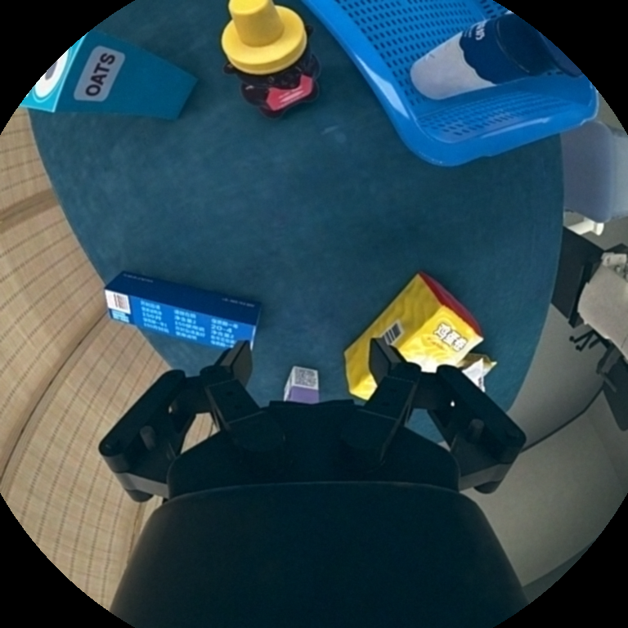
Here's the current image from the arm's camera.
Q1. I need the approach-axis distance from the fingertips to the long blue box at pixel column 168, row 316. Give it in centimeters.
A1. approximately 11.5 centimeters

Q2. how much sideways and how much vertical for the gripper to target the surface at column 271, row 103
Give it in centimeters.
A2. left by 2.9 centimeters, up by 18.0 centimeters

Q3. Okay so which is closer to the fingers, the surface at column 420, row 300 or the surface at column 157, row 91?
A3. the surface at column 420, row 300

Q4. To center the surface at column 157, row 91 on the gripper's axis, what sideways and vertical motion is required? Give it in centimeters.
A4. left by 12.7 centimeters, up by 21.0 centimeters

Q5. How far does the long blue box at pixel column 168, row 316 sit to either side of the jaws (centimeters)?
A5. left by 16.9 centimeters

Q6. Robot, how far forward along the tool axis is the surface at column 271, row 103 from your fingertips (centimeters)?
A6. approximately 3.7 centimeters

